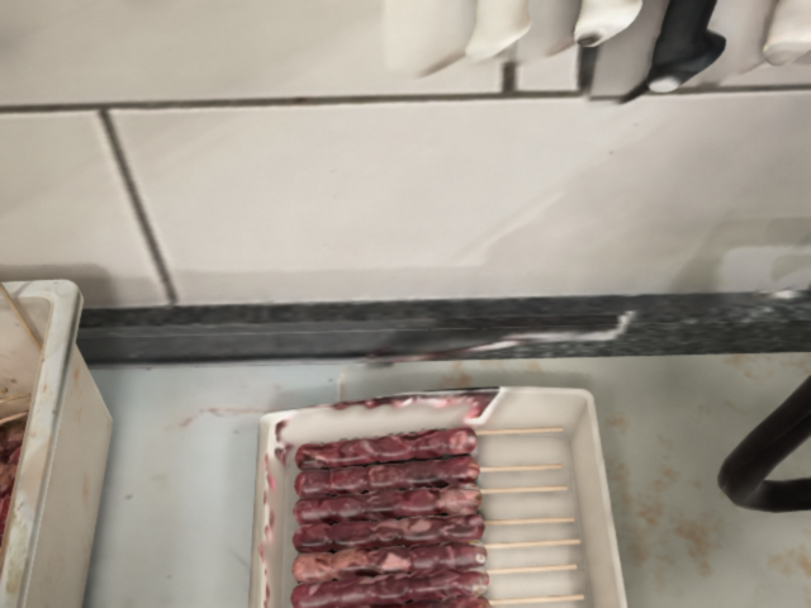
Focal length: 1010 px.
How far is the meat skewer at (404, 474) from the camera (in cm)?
80.9
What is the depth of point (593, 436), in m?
0.789
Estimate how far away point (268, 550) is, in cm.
76.0
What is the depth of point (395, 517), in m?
0.795
